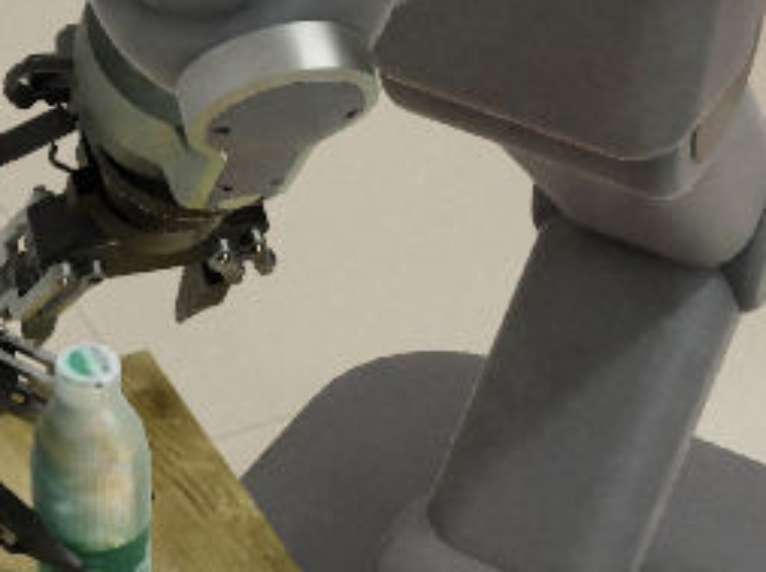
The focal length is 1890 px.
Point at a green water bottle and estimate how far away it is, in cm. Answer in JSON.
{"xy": [107, 464], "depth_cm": 88.5}
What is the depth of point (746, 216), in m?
1.385
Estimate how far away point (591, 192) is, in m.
1.290
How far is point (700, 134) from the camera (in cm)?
107.5
